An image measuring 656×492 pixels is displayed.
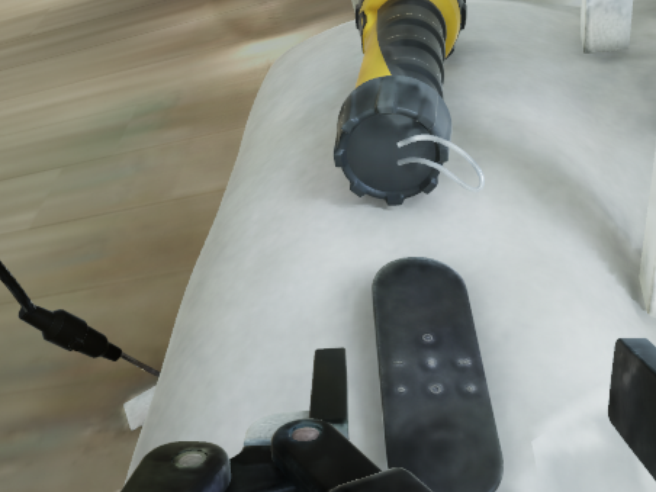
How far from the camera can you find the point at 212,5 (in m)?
1.86

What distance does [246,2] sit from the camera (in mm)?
1809

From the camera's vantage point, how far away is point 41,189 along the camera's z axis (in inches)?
54.30

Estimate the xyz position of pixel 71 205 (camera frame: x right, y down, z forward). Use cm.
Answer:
(-45.8, -7.0, 130.0)

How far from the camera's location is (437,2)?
16.22 inches

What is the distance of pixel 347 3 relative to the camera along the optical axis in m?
1.63

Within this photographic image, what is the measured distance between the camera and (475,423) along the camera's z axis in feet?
0.75

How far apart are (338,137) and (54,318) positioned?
0.41 meters

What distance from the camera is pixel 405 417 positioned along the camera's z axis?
0.756 feet

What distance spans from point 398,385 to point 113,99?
1487 millimetres

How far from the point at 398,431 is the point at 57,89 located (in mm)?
1699

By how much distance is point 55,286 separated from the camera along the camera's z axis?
112.2 centimetres

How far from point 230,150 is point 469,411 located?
1.10m

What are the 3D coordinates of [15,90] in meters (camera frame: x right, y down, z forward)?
(-0.762, -0.375, 1.804)

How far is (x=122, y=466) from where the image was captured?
0.81 metres

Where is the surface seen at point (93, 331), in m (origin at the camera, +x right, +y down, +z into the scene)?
(-0.213, 0.079, 0.650)

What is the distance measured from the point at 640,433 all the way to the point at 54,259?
3.802 feet
